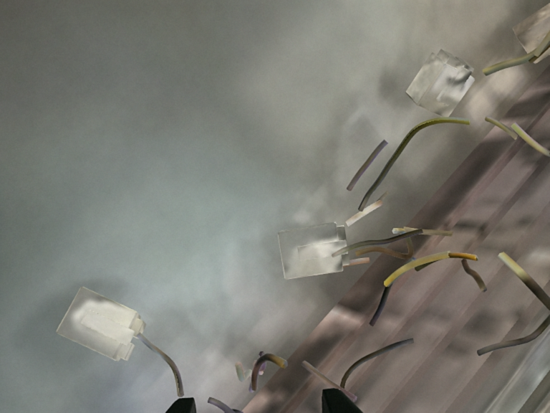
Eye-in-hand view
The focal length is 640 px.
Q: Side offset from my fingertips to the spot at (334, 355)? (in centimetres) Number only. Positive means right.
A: +4.2
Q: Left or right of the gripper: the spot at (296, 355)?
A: right
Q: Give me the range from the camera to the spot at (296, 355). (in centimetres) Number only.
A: 35.3
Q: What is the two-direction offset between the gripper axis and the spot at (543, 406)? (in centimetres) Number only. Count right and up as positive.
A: (+10.9, -8.6)
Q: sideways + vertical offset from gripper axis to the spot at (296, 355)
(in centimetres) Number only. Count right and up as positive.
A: (+2.4, -13.5)
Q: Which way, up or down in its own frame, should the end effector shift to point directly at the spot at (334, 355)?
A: down
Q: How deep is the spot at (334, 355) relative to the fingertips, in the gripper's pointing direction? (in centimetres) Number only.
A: 18.5
